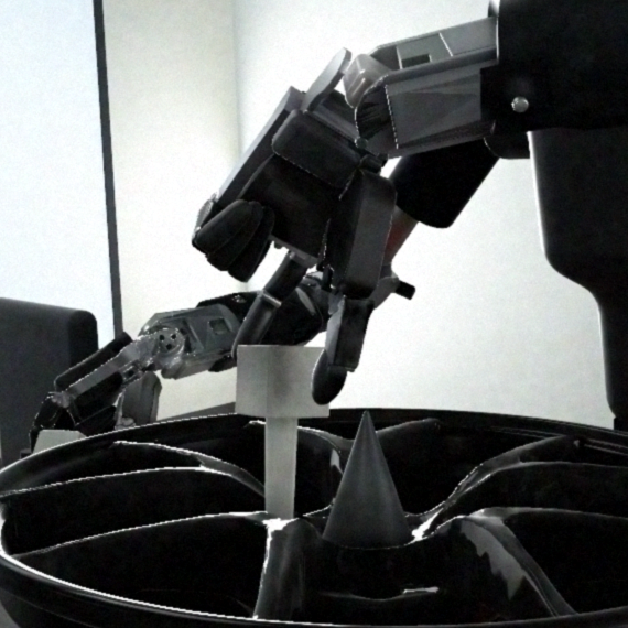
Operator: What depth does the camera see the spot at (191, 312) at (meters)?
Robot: ~0.924 meters
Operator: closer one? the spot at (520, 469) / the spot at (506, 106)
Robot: the spot at (506, 106)
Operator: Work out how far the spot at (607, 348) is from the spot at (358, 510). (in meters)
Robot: ~0.445 meters
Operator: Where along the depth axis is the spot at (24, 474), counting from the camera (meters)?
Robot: ~0.571 meters
